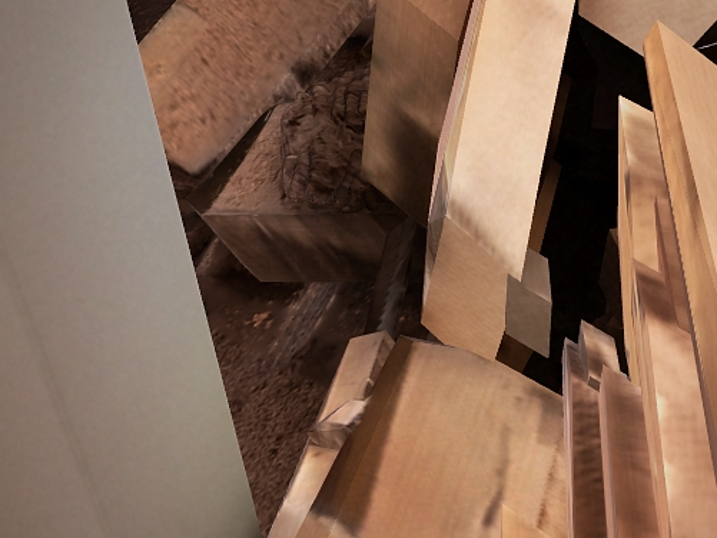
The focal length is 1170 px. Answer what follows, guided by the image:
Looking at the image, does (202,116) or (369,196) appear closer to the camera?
(369,196)

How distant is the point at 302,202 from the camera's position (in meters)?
1.181

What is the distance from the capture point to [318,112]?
1.244 metres

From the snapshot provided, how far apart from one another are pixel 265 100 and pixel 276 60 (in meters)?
0.054

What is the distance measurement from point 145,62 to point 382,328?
1.615 feet

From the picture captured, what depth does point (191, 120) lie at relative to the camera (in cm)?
129.9

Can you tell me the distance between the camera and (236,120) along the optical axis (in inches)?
51.69

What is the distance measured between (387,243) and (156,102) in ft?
1.136

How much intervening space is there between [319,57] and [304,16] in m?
0.053

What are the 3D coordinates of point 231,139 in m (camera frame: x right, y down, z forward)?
(-0.141, -0.143, 1.304)

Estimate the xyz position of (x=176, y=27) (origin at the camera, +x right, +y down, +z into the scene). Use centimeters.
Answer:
(-20.5, -27.2, 133.1)

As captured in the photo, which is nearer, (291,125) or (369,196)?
(369,196)

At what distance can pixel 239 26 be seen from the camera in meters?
1.350

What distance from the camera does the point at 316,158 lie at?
119.5 cm

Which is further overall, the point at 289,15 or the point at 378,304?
the point at 289,15

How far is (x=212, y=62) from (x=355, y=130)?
216 millimetres

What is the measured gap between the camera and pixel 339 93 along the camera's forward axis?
1.258 meters

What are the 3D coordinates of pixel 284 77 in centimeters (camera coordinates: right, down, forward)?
(-8.5, -21.8, 134.5)

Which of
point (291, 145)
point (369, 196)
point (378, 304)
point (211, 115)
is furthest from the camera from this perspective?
point (211, 115)

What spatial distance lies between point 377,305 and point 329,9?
49.1 centimetres

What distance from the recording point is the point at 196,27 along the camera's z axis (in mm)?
1337

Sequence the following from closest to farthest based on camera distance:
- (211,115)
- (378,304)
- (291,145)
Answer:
1. (378,304)
2. (291,145)
3. (211,115)

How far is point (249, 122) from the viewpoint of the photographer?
131.7cm
